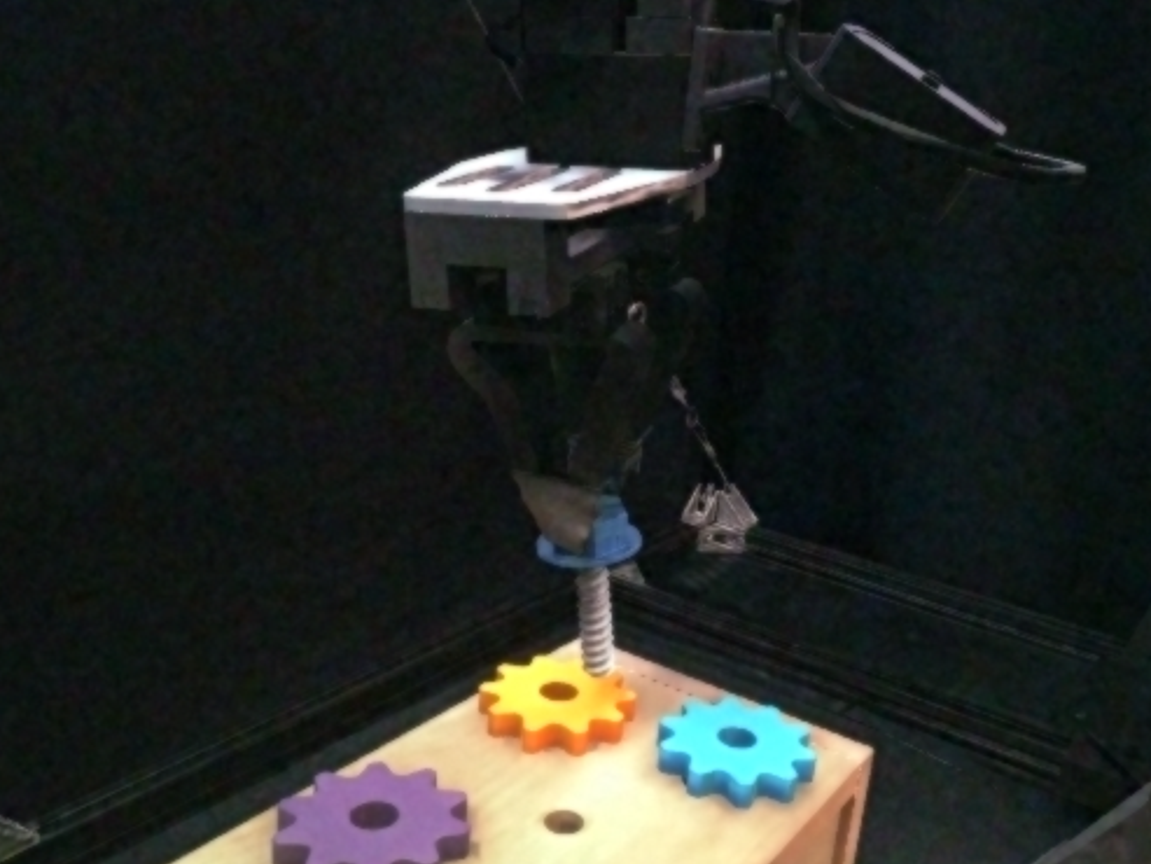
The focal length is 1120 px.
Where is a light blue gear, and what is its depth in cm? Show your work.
Location: (687, 748)
Edges: (658, 736), (814, 769)
Span in pixels = sqrt((814 - 658)**2 + (769 - 736)**2) = 159 px
True span ~ 5.2 cm
Depth = focal length * true span / span in pixels = 1120 * 5.2 / 159 = 36.6 cm
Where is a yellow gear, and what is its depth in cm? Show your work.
Location: (531, 704)
Edges: (479, 702), (634, 710)
Span in pixels = sqrt((634 - 479)**2 + (710 - 702)**2) = 155 px
True span ~ 5.3 cm
Depth = focal length * true span / span in pixels = 1120 * 5.3 / 155 = 38.3 cm
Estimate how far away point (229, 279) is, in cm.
49.4
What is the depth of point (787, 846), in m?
0.334
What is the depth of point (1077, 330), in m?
0.765
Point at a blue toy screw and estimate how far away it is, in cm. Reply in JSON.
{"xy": [619, 542], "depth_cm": 35.5}
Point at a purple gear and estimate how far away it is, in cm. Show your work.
Location: (325, 853)
Edges: (277, 821), (468, 846)
Span in pixels = sqrt((468 - 277)**2 + (846 - 821)**2) = 193 px
True span ~ 5.3 cm
Depth = focal length * true span / span in pixels = 1120 * 5.3 / 193 = 30.8 cm
